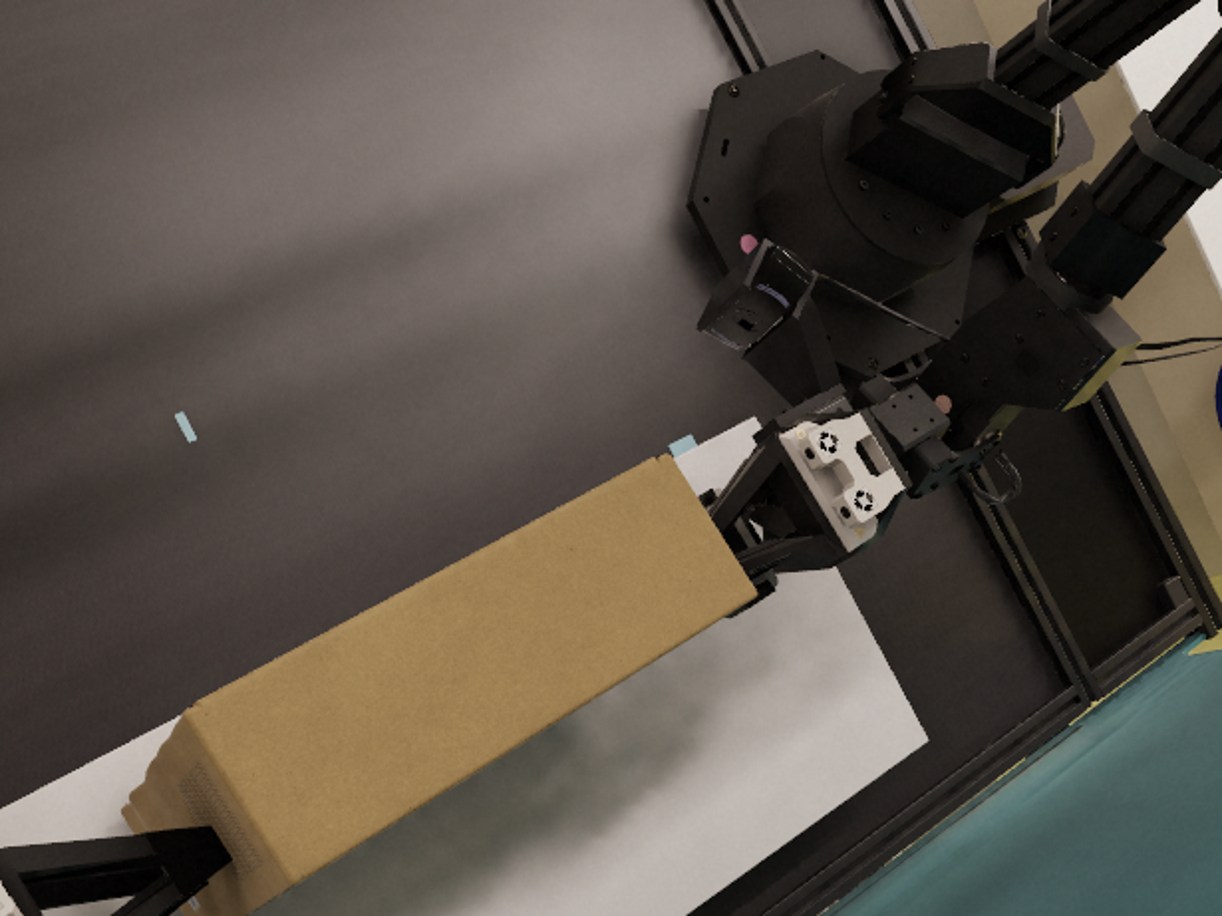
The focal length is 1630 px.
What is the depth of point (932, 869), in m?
0.95
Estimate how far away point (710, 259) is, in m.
1.01
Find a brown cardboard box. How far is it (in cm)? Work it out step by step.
Pixel: (529, 597)
Endpoints: (377, 605), (481, 770)
Size in the image = √((481 - 377)² + (770 - 605)²) = 195 px
Actual size ≈ 7.0 cm
Depth = focal length · actual size / size in the image = 1630 · 7.0 / 195 = 58.5 cm
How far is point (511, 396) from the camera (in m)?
0.93
